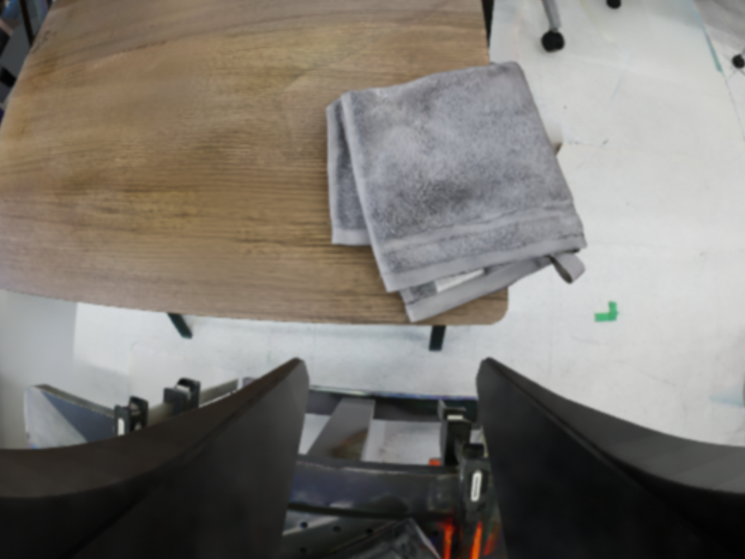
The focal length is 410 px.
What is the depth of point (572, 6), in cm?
122.0
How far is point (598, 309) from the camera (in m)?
0.987
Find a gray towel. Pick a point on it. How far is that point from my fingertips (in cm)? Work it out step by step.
Where the fingertips would meet: pixel (392, 370), depth: about 10.6 cm
Gray towel: pixel (446, 206), depth: about 29.8 cm
Ahead = object depth - fingertip depth = 29.8 - 10.6 = 19.2 cm
Right of the fingertips: about 4.1 cm
Down from the fingertips: about -5.6 cm
Straight-line distance = sqrt(ahead^2 + right^2 + down^2) = sqrt(19.2^2 + 4.1^2 + (-5.6)^2) = 20.4 cm
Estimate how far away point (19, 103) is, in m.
0.362
